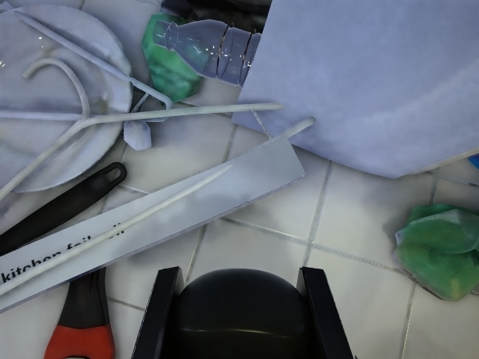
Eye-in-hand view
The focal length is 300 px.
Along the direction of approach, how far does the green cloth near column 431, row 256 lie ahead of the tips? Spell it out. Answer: six inches
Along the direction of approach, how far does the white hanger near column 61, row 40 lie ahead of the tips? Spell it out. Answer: twelve inches
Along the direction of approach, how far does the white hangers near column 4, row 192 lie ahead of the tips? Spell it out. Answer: seven inches
